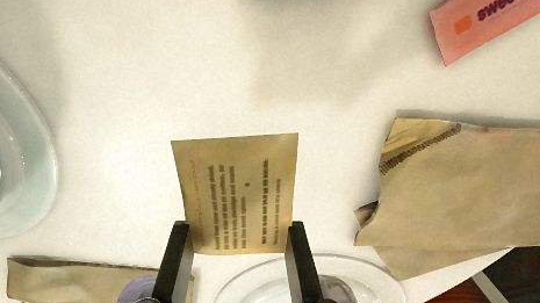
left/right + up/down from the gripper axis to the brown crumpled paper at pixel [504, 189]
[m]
Move the gripper 0.172 m right and 0.012 m down.
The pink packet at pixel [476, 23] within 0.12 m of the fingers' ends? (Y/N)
N
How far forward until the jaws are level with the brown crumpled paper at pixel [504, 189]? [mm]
About 49 mm, forward only.
